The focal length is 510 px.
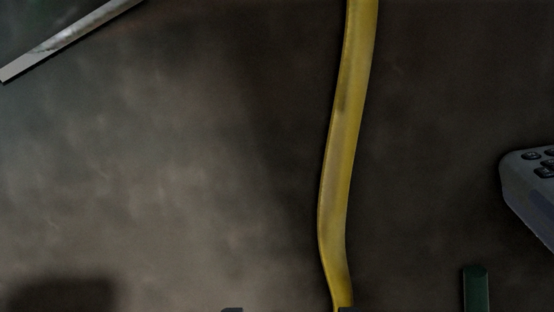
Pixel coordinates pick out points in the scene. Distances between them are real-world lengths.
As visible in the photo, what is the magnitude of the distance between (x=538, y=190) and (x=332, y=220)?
3.03 inches

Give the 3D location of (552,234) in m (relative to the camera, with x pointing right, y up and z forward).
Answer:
(0.094, -0.027, 0.172)

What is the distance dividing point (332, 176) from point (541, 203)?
75 mm

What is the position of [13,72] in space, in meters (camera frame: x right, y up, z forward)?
(-0.099, 0.031, 0.190)

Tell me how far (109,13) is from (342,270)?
0.456 feet

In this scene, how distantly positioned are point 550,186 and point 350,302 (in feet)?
0.316

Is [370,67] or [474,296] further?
[474,296]

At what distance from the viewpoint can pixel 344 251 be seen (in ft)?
0.710

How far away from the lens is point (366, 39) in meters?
0.183

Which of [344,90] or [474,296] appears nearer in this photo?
[344,90]

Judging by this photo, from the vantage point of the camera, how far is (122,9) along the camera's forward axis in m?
0.182

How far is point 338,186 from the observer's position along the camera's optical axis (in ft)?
0.668

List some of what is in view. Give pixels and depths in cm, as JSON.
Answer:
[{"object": "long yellow strip", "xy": [348, 84], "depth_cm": 18.9}, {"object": "green screwdriver", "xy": [481, 301], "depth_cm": 22.5}]

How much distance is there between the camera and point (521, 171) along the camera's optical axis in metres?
0.192

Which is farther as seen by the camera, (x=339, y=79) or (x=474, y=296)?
(x=474, y=296)

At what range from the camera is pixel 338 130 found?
0.641ft

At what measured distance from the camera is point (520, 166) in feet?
0.638

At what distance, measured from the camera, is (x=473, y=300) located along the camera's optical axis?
22.6cm
